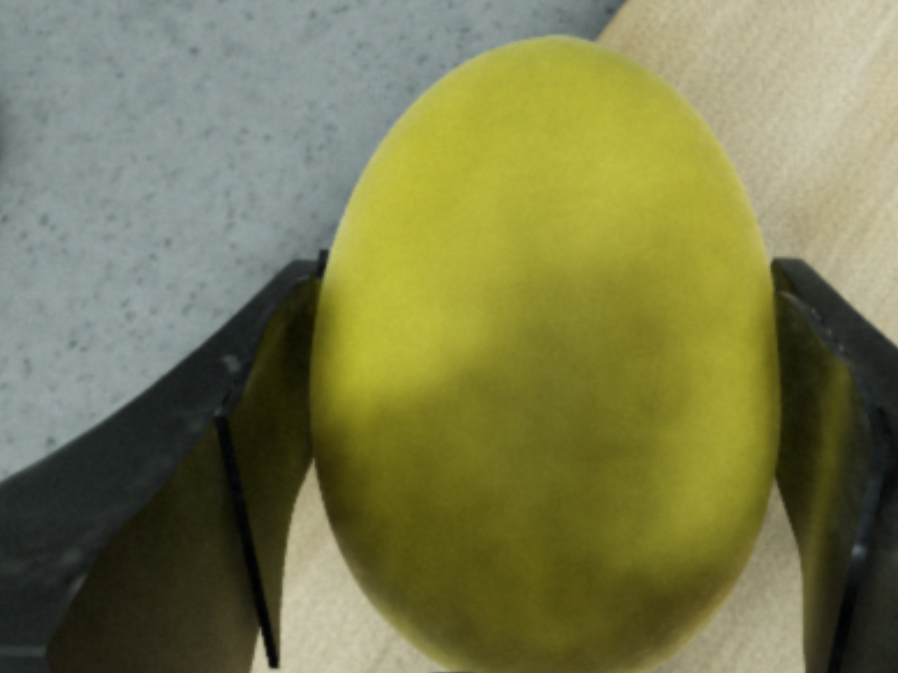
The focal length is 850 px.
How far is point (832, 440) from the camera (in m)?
0.088
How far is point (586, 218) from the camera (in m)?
0.092
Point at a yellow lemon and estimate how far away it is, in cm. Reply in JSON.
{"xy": [528, 477], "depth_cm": 8.6}
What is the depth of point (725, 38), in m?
0.186
